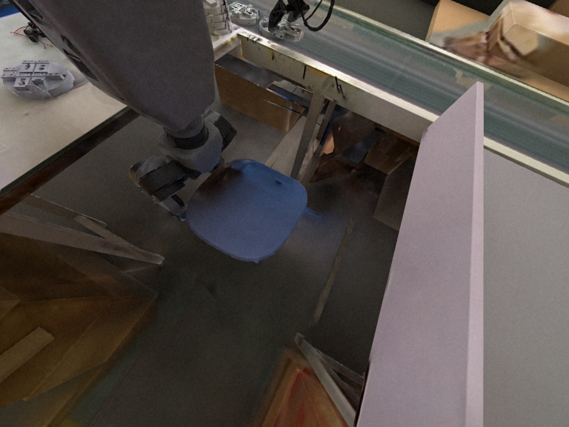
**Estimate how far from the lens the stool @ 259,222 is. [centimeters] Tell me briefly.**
Maybe 63.5 cm.

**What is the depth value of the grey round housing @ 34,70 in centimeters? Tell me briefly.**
It's roughly 35.0 cm from the lens.

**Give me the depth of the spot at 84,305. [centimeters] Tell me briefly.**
The camera is 52.8 cm from the spot at 84,305.

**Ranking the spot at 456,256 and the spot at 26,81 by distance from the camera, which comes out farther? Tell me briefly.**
The spot at 26,81 is further away.

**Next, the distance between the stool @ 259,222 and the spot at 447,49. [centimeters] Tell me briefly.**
About 102.8 cm, straight-line.

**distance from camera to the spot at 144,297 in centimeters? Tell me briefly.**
Roughly 78.8 cm from the viewpoint.

